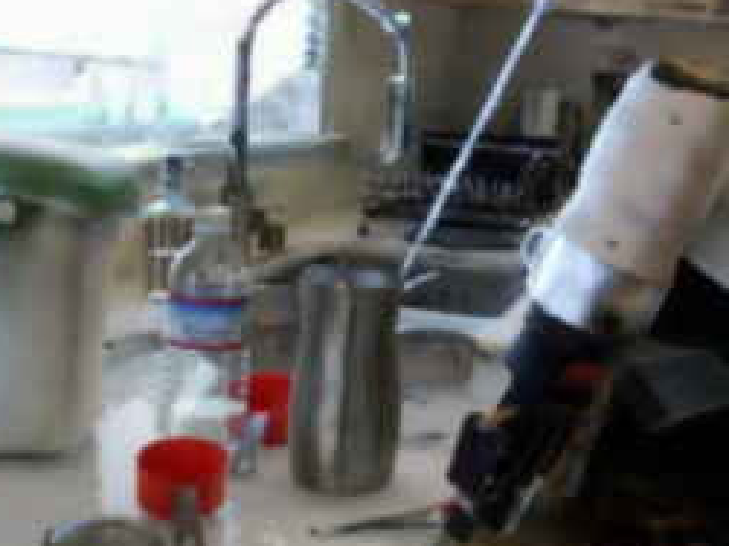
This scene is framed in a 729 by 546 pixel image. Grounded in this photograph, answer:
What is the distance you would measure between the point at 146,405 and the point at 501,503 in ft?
1.31

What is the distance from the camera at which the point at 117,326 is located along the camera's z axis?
1482 mm

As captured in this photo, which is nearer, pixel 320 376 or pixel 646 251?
pixel 646 251

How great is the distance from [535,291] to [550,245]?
0.03 m

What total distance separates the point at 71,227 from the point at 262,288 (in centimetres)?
43.0

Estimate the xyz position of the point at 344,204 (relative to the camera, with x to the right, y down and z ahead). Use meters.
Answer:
(-0.041, -0.147, 2.744)

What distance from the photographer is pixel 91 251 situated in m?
0.97

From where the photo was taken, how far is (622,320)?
79.0 cm

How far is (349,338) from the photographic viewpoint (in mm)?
924

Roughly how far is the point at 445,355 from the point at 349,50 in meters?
1.58

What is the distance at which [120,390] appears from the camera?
1211 millimetres

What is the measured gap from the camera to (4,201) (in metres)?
0.92

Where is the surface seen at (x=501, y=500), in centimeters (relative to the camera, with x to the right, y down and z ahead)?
(9.8, 16.3, 89.5)

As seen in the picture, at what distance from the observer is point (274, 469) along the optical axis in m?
1.00

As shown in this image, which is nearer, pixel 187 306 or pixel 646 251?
pixel 646 251

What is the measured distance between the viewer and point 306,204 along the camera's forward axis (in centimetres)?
250.2
